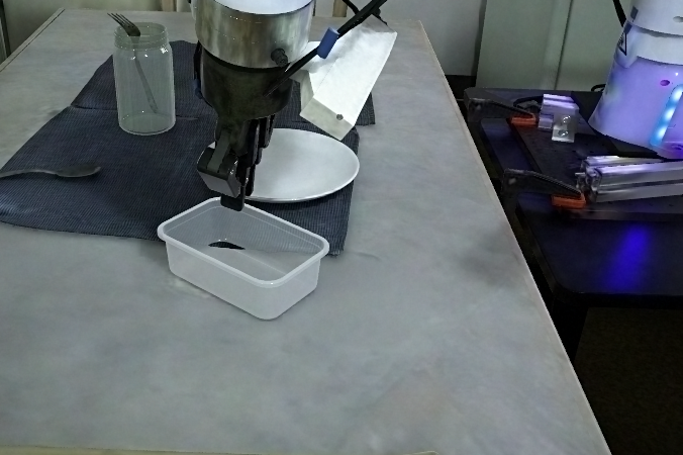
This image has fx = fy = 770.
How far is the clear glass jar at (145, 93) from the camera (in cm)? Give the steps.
Physical size ~ 15.3 cm
Opposite edges: (139, 22), (149, 134)
Size in pixels = sqrt((149 - 139)**2 + (134 - 22)**2) = 112 px
Depth = focal length * physical size / size in pixels = 770 * 15.3 / 112 = 105.2 cm
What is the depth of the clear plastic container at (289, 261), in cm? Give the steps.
Physical size ~ 16.4 cm
Opposite edges: (165, 221), (315, 288)
Size in pixels = sqrt((315 - 165)**2 + (288 - 221)**2) = 164 px
Depth = focal length * physical size / size in pixels = 770 * 16.4 / 164 = 77.0 cm
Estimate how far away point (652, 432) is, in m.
1.637
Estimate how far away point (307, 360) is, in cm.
66.7
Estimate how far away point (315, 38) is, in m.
1.468
